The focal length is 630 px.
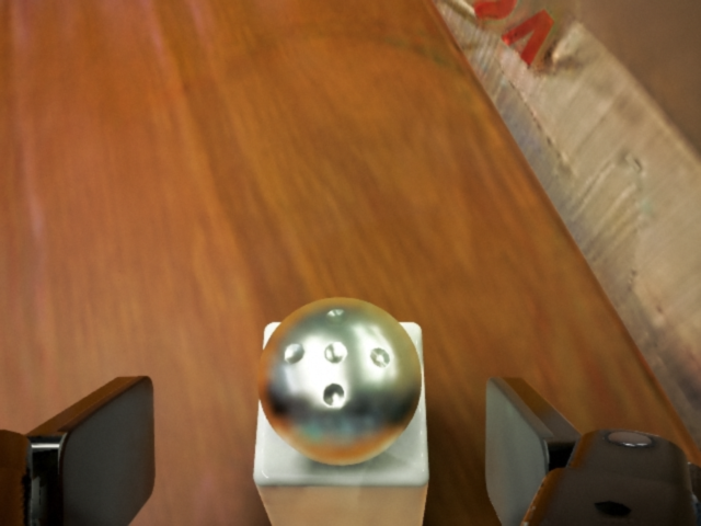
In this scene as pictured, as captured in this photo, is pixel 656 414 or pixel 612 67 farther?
pixel 612 67

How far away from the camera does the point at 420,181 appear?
20.0 cm

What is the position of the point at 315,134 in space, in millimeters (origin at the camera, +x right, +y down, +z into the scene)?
(-12, -43, 210)

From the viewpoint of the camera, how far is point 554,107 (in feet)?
0.71

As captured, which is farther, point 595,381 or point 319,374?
point 595,381

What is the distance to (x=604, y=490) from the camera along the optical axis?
4.8cm

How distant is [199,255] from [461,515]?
103mm

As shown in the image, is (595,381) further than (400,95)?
No

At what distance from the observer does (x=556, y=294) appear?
0.18m

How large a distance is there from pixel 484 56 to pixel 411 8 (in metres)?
0.04

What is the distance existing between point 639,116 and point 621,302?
0.204ft

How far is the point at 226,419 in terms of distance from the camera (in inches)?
6.49

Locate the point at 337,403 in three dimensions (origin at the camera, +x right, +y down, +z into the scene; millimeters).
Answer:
(-2, 20, 87)

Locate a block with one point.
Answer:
(360, 390)

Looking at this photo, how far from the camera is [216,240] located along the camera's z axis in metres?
0.19

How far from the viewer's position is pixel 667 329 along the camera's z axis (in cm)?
19.4

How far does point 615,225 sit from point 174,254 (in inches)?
5.50

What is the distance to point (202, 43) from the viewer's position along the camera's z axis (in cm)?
23.1
